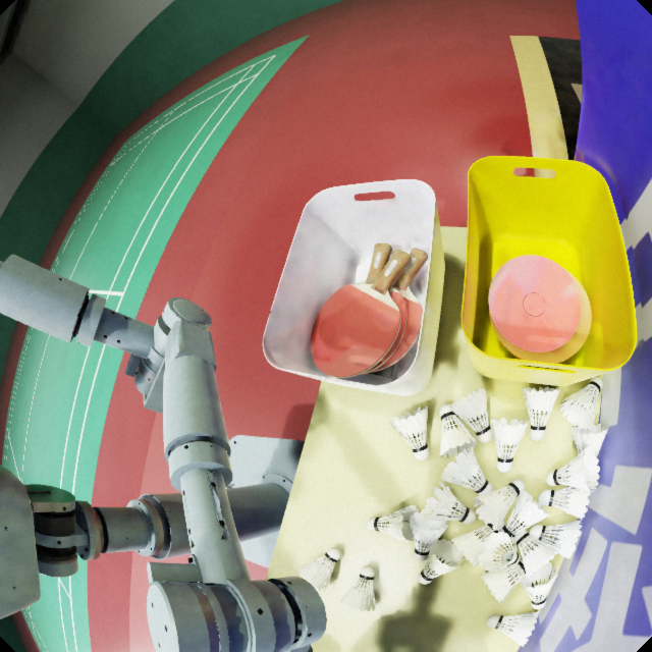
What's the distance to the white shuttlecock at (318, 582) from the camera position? 41.3 cm.
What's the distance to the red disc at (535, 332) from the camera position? 42.5 cm.
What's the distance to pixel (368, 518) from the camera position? 47.2 cm.
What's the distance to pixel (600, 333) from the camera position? 33.2 cm.
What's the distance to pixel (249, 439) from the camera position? 108.1 cm.
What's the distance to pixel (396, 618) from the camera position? 36.9 cm.
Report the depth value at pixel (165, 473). 166.6 cm.
